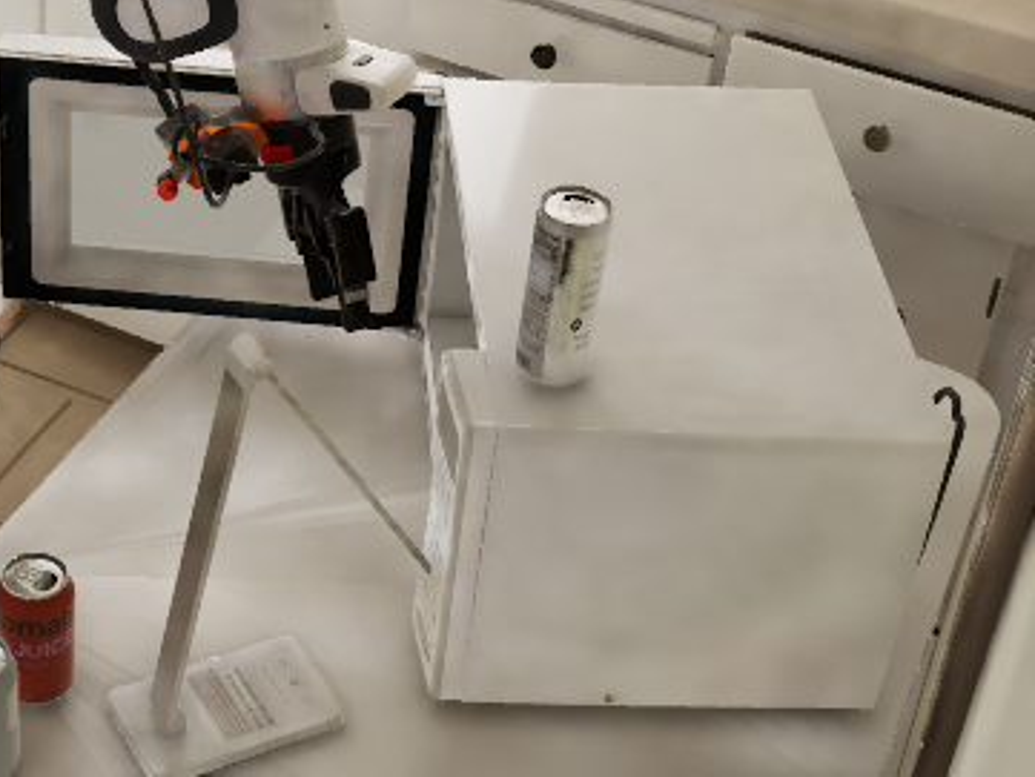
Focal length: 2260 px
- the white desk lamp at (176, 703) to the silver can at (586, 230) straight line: 0.50 m.
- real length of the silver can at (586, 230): 0.16 m.
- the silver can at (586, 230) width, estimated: 0.05 m.
